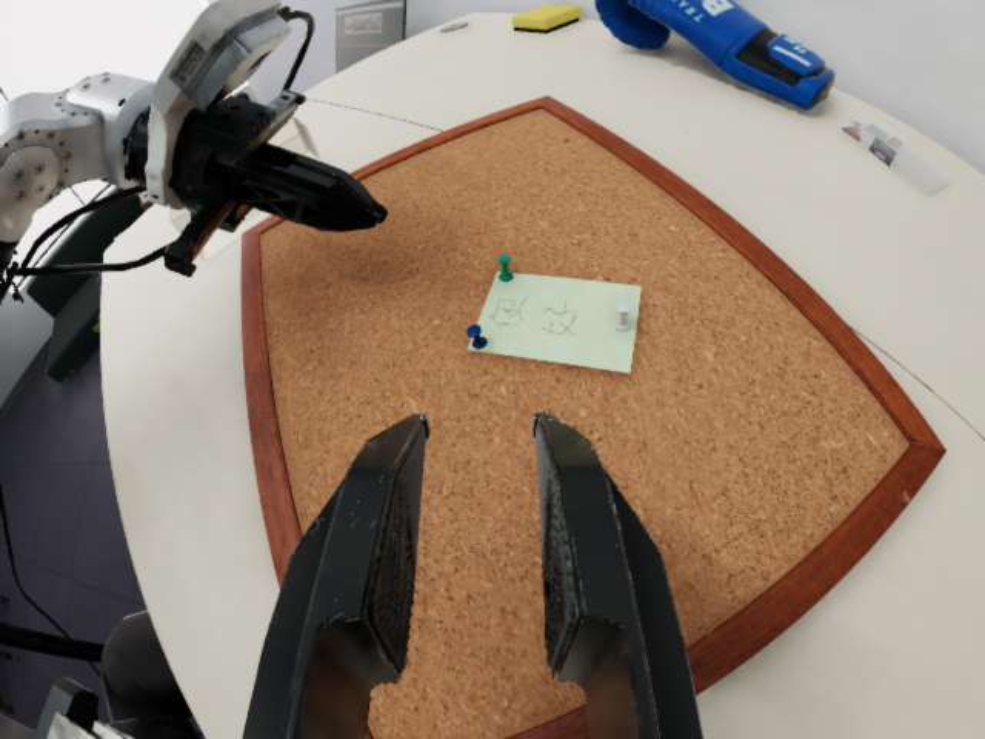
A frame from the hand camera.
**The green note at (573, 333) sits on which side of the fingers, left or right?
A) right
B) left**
A

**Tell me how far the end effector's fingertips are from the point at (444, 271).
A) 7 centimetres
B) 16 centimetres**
B

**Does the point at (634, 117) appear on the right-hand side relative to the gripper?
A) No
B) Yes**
B

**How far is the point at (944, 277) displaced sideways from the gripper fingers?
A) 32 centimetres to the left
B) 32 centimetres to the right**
B

